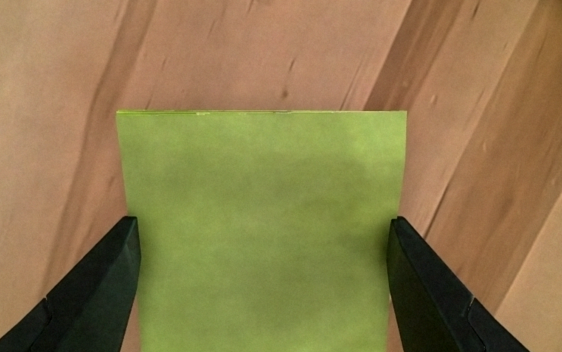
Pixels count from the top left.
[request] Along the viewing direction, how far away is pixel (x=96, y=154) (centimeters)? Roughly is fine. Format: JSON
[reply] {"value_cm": 19}
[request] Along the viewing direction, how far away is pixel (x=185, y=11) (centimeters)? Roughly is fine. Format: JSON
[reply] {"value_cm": 18}
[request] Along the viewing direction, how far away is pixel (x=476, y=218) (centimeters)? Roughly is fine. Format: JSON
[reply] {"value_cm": 20}
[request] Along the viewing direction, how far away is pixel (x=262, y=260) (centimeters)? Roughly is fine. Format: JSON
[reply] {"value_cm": 14}
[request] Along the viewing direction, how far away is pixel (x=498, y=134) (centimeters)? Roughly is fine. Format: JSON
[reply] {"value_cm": 19}
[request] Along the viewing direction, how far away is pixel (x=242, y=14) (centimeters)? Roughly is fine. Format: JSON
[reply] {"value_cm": 18}
